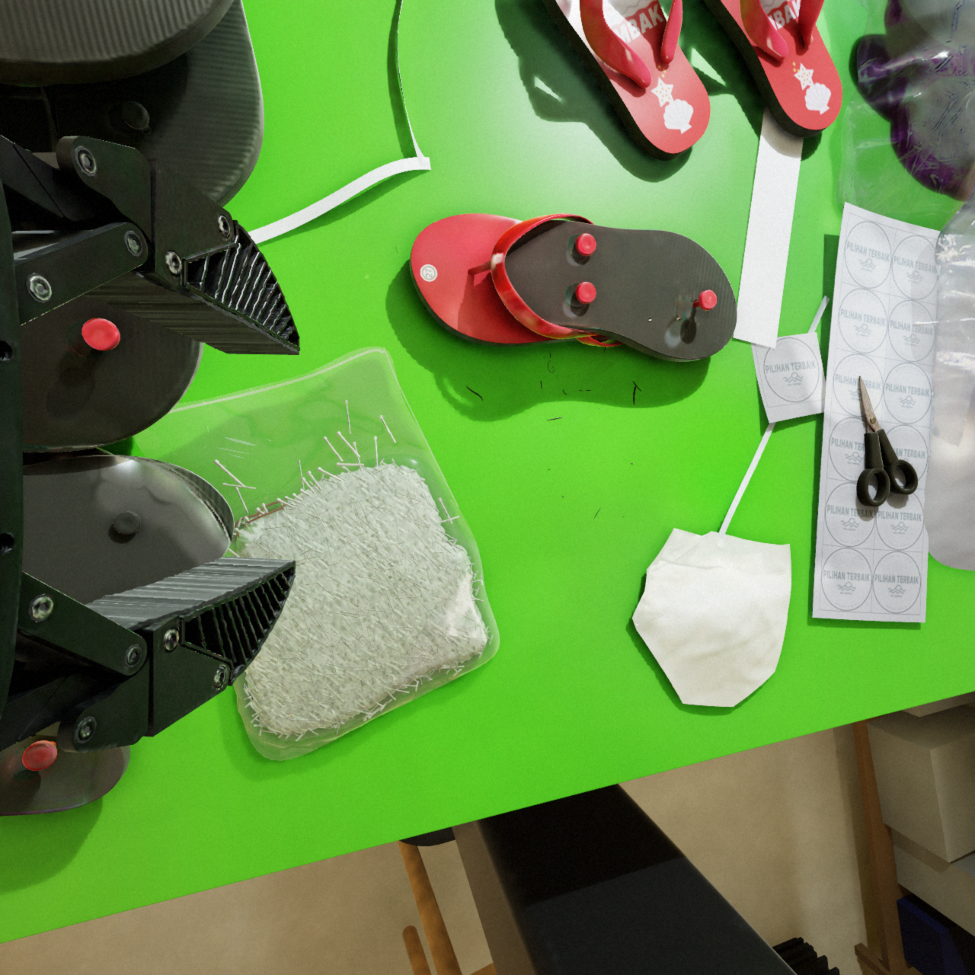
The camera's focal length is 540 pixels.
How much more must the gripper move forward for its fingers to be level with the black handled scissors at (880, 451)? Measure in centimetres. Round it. about 24 centimetres
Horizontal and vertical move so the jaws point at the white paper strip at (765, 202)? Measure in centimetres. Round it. right 26 centimetres and up 19 centimetres
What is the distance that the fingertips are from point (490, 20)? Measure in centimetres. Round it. about 33 centimetres
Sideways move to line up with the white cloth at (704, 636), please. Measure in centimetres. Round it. right 20 centimetres
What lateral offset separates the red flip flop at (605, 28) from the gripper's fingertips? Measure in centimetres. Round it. right 13 centimetres
